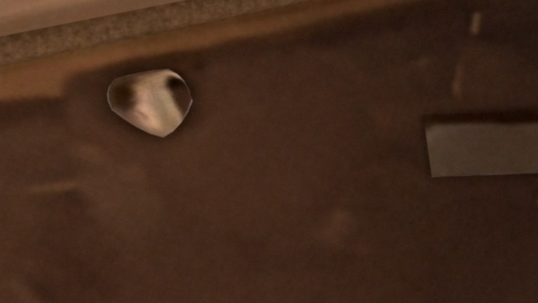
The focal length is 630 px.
Question: Determine whether the small cream brown chip at x=160, y=115 is narrower than 1 cm. (yes/no)
Answer: no

Question: So how far away from us is the small cream brown chip at x=160, y=115 in this picture in centimetres? Reply in plain English.
Answer: Looking through the camera, the small cream brown chip at x=160, y=115 is about 23.5 cm away.

